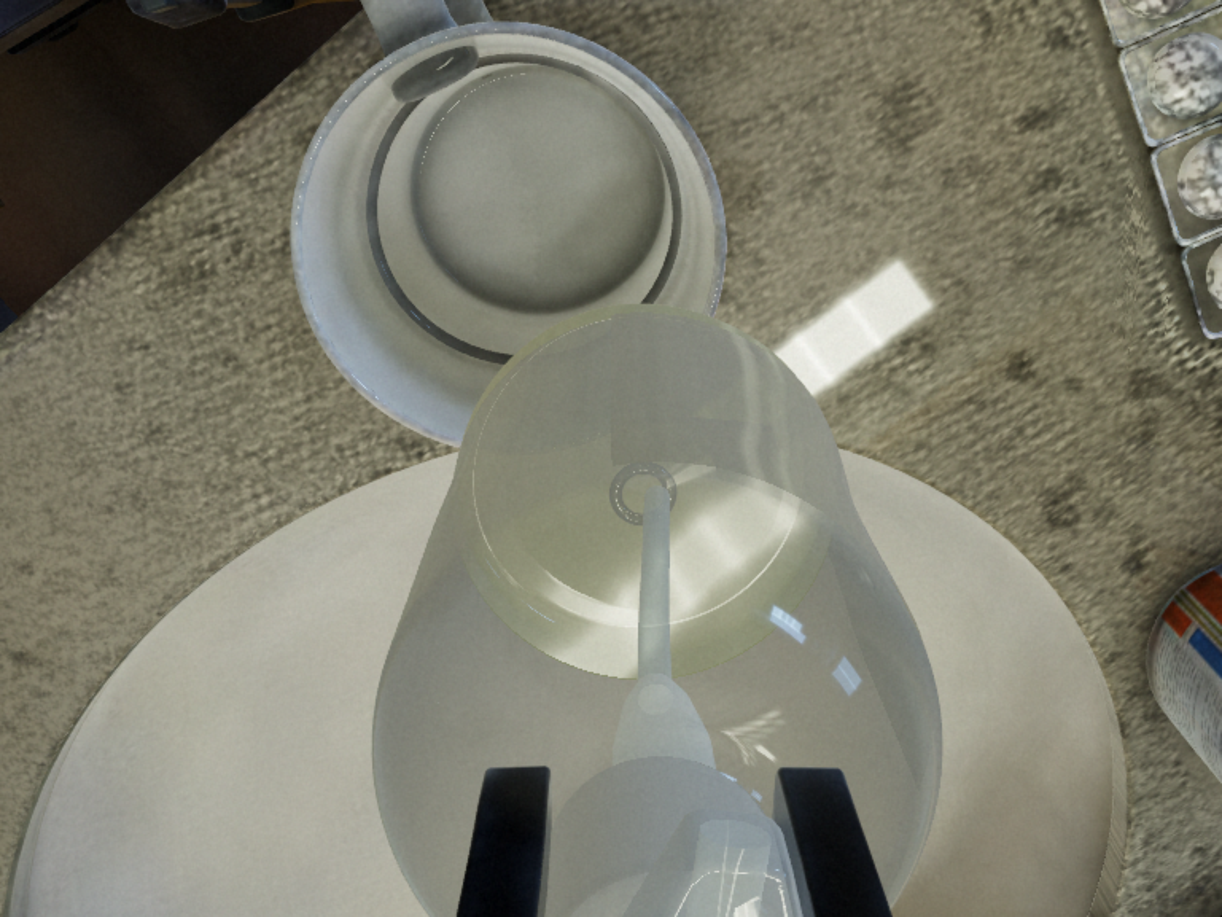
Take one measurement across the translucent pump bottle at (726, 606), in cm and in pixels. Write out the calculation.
Physical size ≈ 6.1 cm
Edge pixels: (402, 612), (906, 603)
Size in pixels = √((906 - 402)² + (612 - 603)²) = 504 px
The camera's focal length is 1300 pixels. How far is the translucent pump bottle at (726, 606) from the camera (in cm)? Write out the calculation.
Distance = focal length · physical size / size in pixels = 1300 · 6.1 / 504 = 15.7 cm
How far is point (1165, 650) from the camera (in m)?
0.404
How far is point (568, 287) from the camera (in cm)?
36.5
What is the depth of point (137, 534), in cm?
41.3
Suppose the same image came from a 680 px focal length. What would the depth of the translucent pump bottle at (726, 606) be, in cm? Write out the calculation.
Distance = focal length · physical size / size in pixels = 680 · 6.1 / 504 = 8.2 cm
